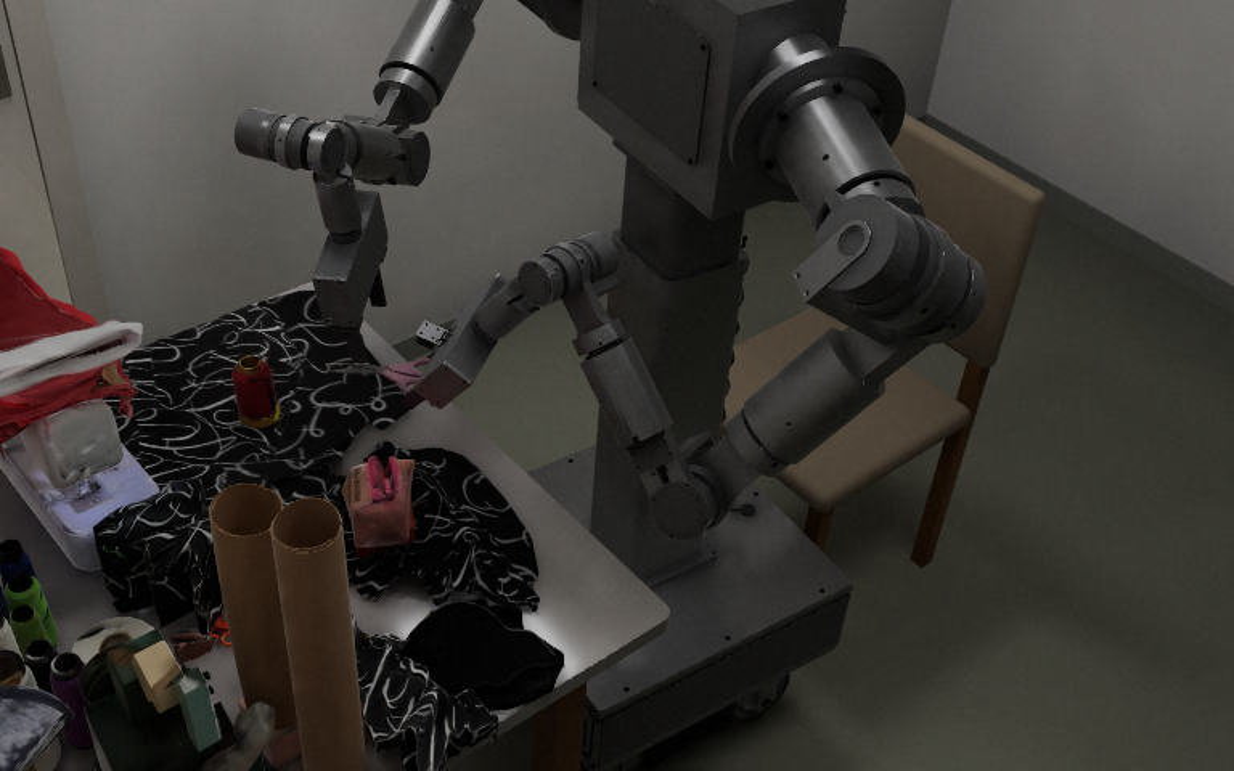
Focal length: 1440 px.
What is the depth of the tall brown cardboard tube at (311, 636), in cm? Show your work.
True size ≈ 6.8 cm
Edge pixels: (286, 639), (353, 632)
Apparent size = √((353 − 286)² + (639 − 632)²) = 67 px
Distance = focal length × true size / apparent size = 1440 × 6.8 / 67 = 146.1 cm
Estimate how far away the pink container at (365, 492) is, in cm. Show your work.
True size ≈ 12.1 cm
Edge pixels: (377, 456), (377, 545)
Apparent size = 545 − 456 = 89 px
Distance = focal length × true size / apparent size = 1440 × 12.1 / 89 = 195.8 cm
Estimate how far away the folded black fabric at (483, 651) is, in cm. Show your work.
True size ≈ 17.4 cm
Edge pixels: (437, 610), (536, 698)
Apparent size = √((536 − 437)² + (698 − 610)²) = 132 px
Distance = focal length × true size / apparent size = 1440 × 17.4 / 132 = 189.8 cm
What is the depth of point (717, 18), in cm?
170.3
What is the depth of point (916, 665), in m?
2.87
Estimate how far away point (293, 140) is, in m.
1.68
